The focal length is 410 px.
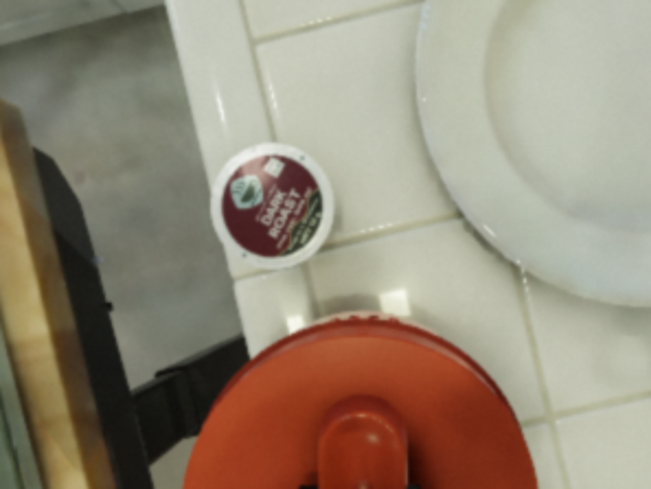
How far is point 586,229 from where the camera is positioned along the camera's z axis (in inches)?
6.90

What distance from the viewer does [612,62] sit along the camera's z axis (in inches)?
7.38

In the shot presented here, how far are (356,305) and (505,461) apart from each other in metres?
0.10

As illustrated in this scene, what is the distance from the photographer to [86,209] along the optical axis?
1.27 metres

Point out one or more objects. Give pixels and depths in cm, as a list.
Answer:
- small coffee pod (283, 229): 16.9 cm

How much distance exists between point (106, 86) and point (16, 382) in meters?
1.12

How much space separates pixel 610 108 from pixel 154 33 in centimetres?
133.3

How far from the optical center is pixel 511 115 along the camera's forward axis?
0.19 meters

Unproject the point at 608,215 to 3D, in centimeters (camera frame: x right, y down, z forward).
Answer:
(13.9, -1.3, 18.1)

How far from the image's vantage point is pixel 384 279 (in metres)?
0.21

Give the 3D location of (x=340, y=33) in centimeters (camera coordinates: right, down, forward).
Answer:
(1.3, -10.6, 22.0)

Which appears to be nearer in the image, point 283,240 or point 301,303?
point 283,240

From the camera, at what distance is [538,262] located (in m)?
0.17

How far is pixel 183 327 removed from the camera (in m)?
1.21

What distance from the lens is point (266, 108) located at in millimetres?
224

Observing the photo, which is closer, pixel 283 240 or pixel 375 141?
pixel 283 240

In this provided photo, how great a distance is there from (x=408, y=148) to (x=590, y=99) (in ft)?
0.29
